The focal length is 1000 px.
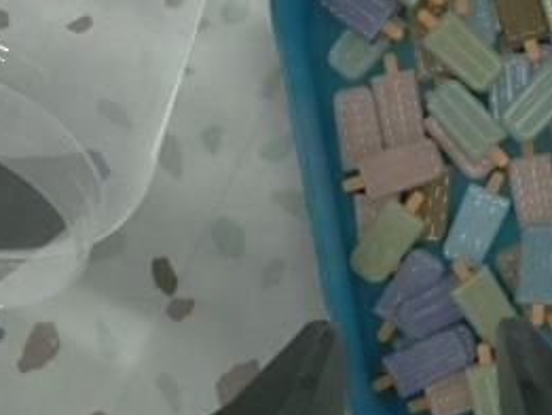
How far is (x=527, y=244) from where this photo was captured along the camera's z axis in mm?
325

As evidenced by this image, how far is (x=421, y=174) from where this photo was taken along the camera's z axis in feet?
1.089

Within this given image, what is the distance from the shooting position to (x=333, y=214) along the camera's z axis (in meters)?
0.336

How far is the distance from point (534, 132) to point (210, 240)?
11.9 cm

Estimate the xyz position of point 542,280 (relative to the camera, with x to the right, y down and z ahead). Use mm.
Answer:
(89, 24, 324)

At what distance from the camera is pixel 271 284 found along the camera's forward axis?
356mm

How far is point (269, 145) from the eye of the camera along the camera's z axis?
14.05 inches

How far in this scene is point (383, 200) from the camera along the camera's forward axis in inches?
13.39

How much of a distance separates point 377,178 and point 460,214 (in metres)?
0.031

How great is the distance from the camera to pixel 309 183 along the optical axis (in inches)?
12.13

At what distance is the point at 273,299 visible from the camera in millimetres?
356

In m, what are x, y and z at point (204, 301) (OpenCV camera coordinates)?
(-0.025, 0.034, 0.361)
